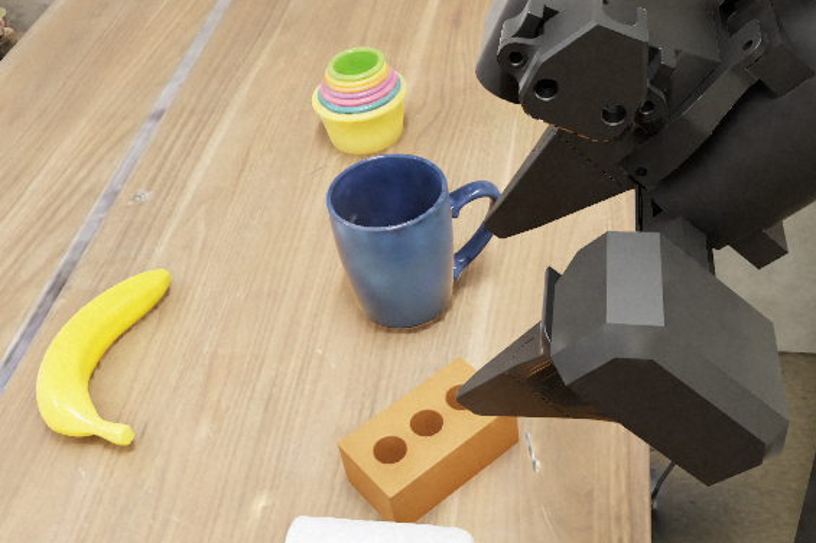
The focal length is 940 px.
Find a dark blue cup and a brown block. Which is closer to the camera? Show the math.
Dark blue cup: at (397, 189), depth ≈ 68.6 cm
Brown block: at (431, 433), depth ≈ 59.1 cm
Compare the depths: 59.1 < 68.6
Answer: brown block
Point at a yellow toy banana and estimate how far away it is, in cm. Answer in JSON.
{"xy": [120, 309], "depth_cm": 71.9}
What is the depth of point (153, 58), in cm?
107.3
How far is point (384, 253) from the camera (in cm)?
62.0
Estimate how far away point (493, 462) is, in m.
0.583
